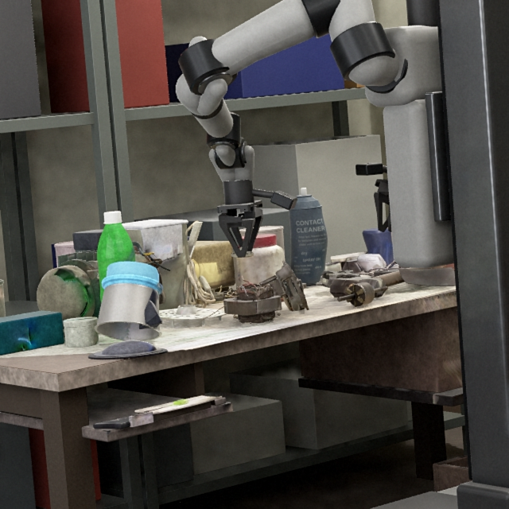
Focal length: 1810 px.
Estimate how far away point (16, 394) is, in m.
3.060
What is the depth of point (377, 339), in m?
3.632
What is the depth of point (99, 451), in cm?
414.5
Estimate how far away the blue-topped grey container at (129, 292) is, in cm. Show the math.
Physical span ≈ 9.8 cm
Opposite edges: (101, 300), (158, 301)
Span in the image = √((158 - 101)² + (301 - 300)²) = 57 px
Distance from the camera = focal length · physical span / span in the image = 1810 · 9.8 / 57 = 311.2 cm
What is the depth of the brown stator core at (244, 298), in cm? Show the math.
Physical span ≈ 7.6 cm
Opposite edges: (242, 322), (247, 281)
Span in the image = √((247 - 242)² + (322 - 281)²) = 41 px
Distance from the camera = focal length · physical span / span in the image = 1810 · 7.6 / 41 = 335.5 cm
